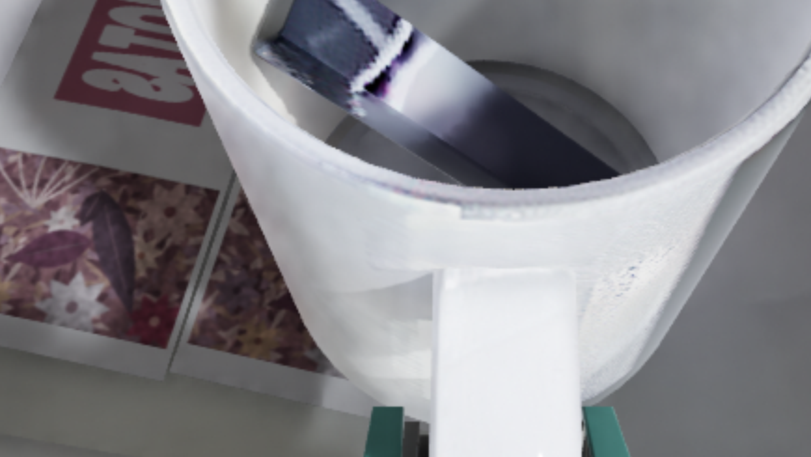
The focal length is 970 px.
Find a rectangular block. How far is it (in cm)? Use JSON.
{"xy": [338, 28], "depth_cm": 14.9}
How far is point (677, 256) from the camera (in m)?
0.12
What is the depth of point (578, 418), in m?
0.10
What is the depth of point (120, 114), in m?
0.29
